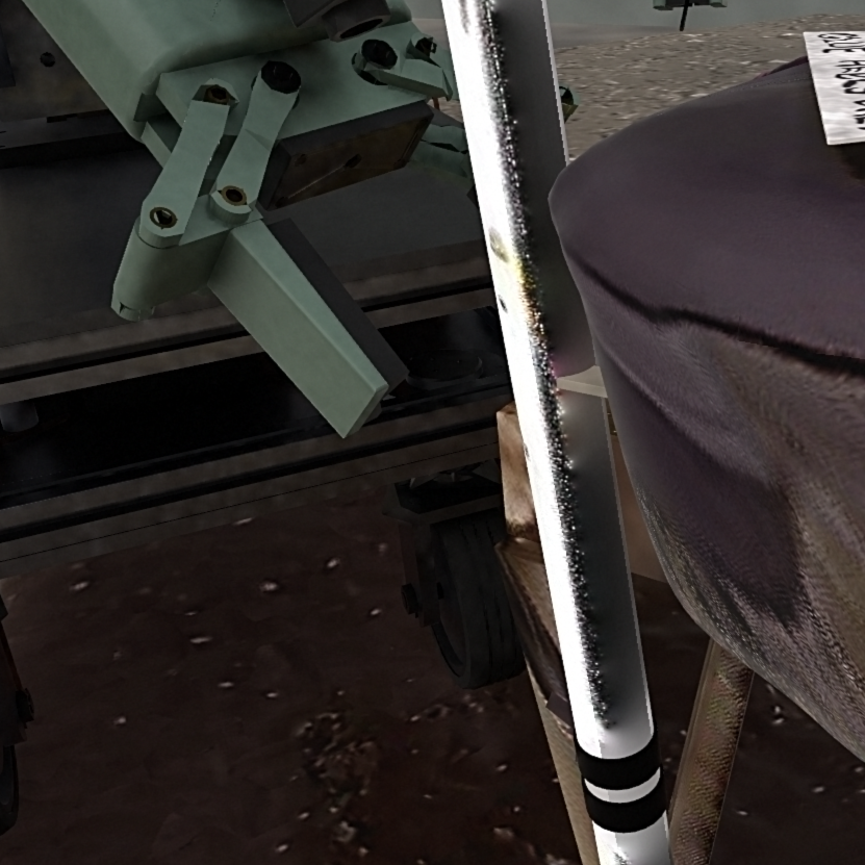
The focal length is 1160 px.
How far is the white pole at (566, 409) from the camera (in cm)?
29.0
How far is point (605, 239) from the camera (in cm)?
20.2
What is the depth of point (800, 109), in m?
0.219
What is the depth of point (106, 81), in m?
0.297
